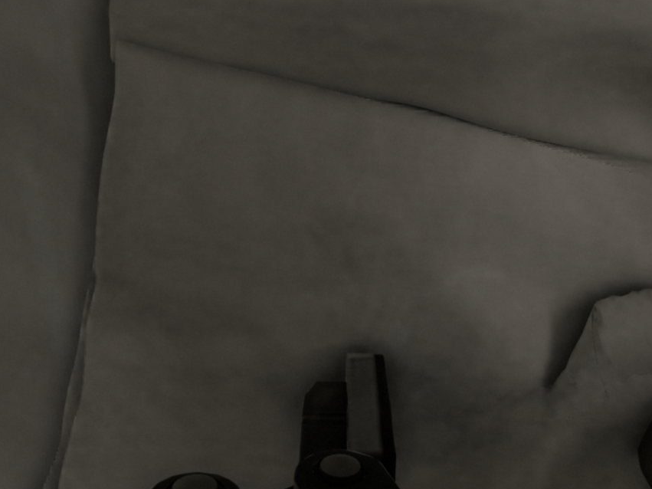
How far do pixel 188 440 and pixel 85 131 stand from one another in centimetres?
6.0

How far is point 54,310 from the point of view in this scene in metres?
0.183

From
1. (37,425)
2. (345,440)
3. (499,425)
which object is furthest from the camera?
(37,425)

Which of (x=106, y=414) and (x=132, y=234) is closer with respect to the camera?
(x=132, y=234)

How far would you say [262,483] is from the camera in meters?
0.176

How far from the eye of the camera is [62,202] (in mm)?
177

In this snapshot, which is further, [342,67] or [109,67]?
[109,67]

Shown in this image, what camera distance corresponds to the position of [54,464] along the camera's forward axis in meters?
0.180

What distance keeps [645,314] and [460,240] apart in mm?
32

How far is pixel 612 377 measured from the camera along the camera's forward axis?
147mm

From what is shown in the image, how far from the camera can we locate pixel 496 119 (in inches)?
5.89

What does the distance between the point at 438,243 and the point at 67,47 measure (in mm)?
75

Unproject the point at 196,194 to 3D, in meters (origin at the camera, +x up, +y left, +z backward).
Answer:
(0.008, 0.021, -0.150)

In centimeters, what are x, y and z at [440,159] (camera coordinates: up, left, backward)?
(1.4, -1.9, -15.3)

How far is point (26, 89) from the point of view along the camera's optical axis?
0.170 metres

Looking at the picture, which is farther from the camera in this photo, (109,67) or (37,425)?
(37,425)

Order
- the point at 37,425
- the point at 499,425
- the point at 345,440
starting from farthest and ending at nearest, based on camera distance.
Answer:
the point at 37,425
the point at 499,425
the point at 345,440

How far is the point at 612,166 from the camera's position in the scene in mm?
151

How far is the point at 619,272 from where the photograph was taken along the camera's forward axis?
15.1 centimetres

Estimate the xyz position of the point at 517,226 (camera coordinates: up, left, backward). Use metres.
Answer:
(0.003, -0.031, -0.153)

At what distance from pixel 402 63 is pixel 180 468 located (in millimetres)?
85

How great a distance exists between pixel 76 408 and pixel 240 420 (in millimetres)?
32
